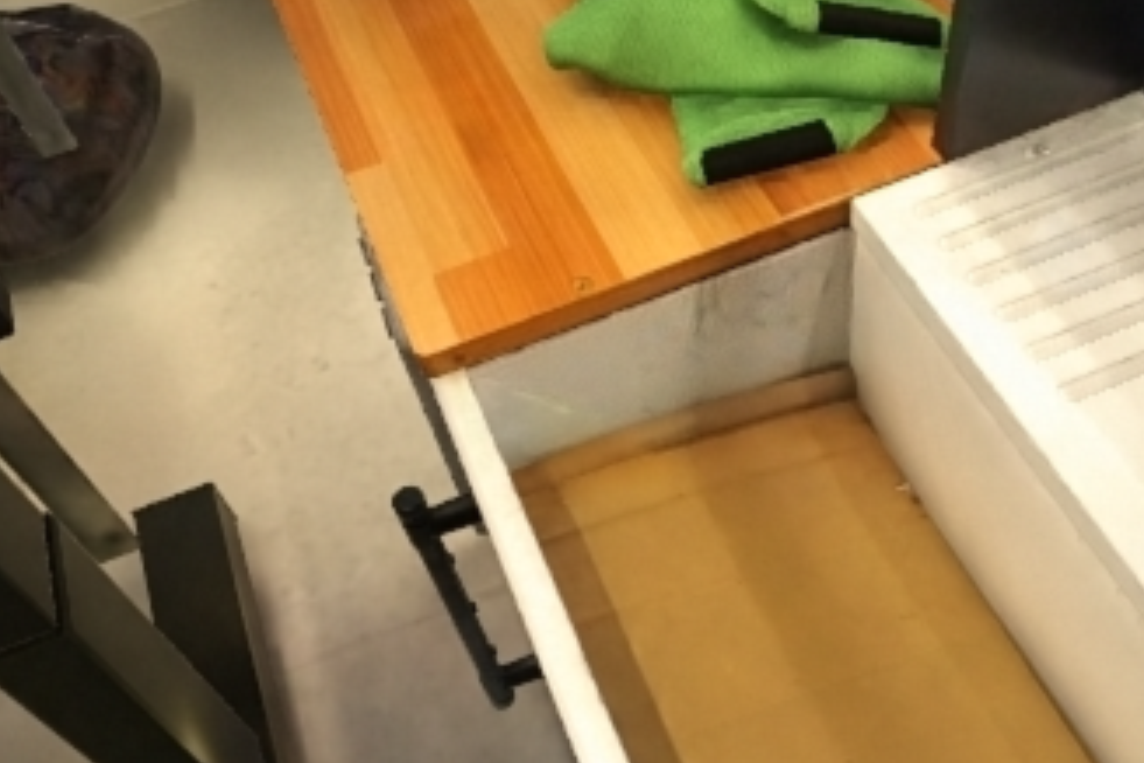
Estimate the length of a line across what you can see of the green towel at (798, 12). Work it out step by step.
Physical size ≈ 14.0 cm
Opposite edges: (564, 12), (941, 12)
Size in pixels = 941 - 564 = 377 px
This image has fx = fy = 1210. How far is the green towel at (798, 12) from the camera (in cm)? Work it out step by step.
Distance = focal length * physical size / size in pixels = 1210 * 14.0 / 377 = 44.9 cm
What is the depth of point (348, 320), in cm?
123.9
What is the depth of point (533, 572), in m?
0.37
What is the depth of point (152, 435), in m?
1.18
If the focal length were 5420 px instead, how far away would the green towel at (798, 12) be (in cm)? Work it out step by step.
Distance = focal length * physical size / size in pixels = 5420 * 14.0 / 377 = 201.3 cm
